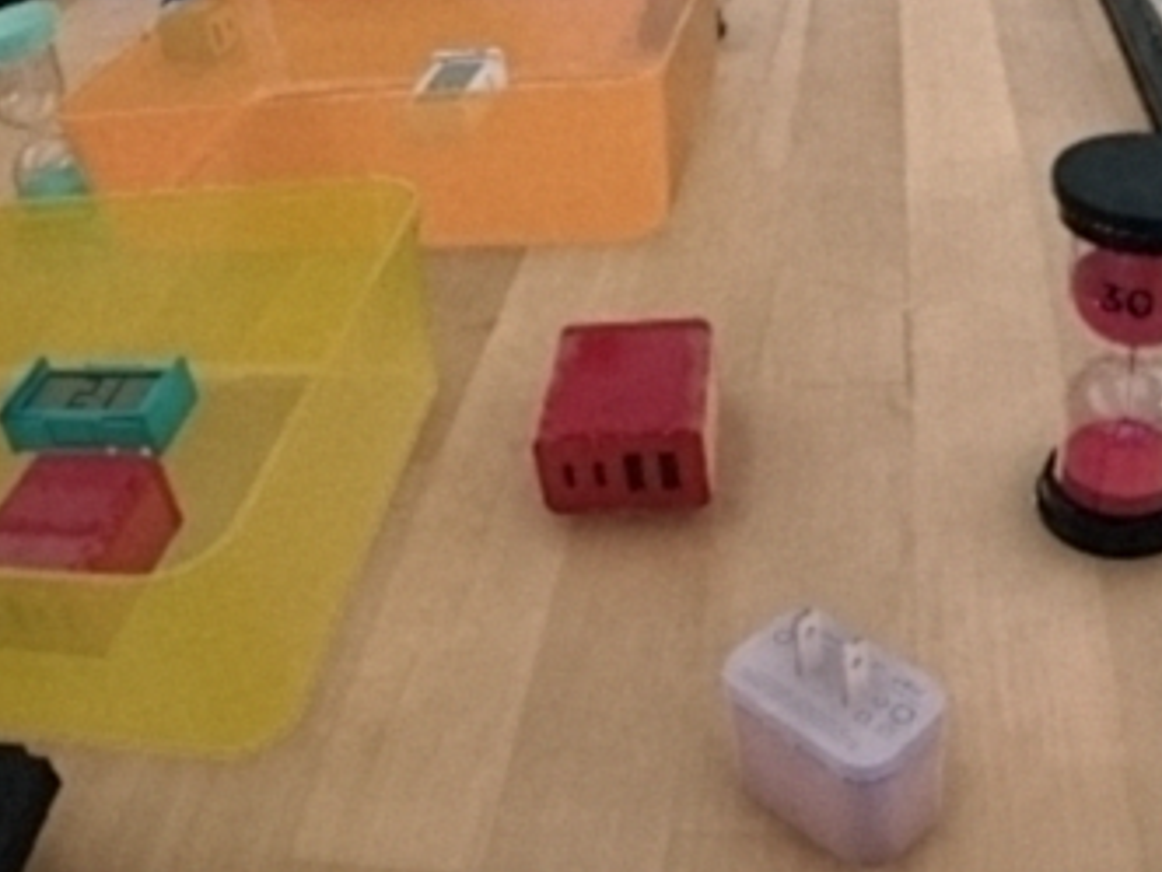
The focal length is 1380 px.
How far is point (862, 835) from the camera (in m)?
0.27
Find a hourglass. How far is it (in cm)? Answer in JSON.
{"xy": [1153, 183], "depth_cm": 30.6}
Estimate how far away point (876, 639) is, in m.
0.33
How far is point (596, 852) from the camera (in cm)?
28.2
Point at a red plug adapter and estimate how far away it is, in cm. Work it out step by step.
Pixel: (649, 432)
Endpoints: (539, 416), (716, 416)
Size in the image = 716 - 539 = 177 px
True size ~ 4.8 cm
Depth = focal length * true size / size in the image = 1380 * 4.8 / 177 = 37.4 cm
